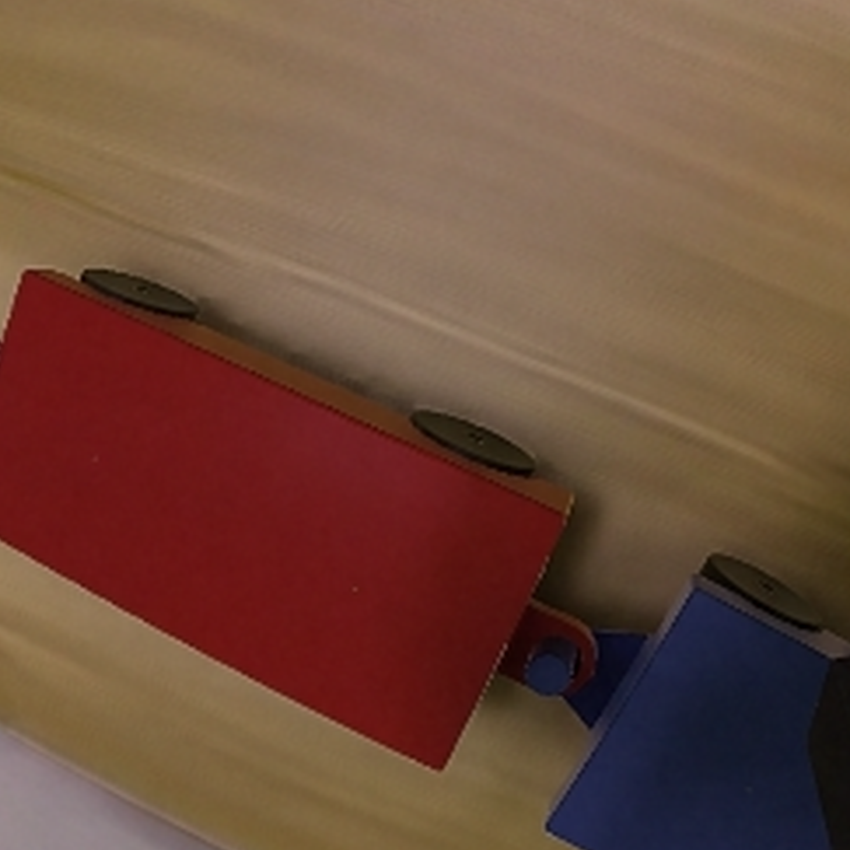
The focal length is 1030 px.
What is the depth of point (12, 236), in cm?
30.5
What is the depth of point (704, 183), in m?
0.247
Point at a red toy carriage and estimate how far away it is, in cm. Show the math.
Position in the image: (208, 508)
Endpoints: (193, 650), (327, 381)
Apparent size = √((327 - 193)² + (650 - 381)²) = 301 px
True size ≈ 7.6 cm
Distance = focal length × true size / apparent size = 1030 × 7.6 / 301 = 26.0 cm
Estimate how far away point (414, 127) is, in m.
0.266
